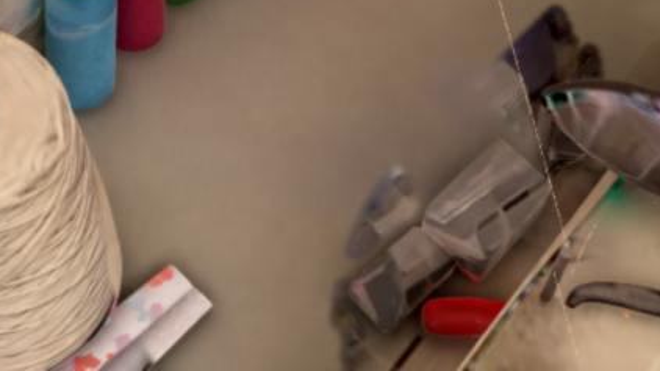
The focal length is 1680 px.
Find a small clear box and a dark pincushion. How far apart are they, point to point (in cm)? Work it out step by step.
Small clear box: at (473, 198), depth ≈ 93.1 cm
Dark pincushion: at (646, 129), depth ≈ 70.0 cm
Difference across the image ≈ 7.8 cm
Depth difference = 93.1 − 70.0 = 23.1 cm
Distance = √(difference across the image² + depth difference²) = √(7.8² + 23.1²) = 24.4 cm
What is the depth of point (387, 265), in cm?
92.9
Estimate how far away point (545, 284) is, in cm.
69.2
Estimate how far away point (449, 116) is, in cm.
99.3
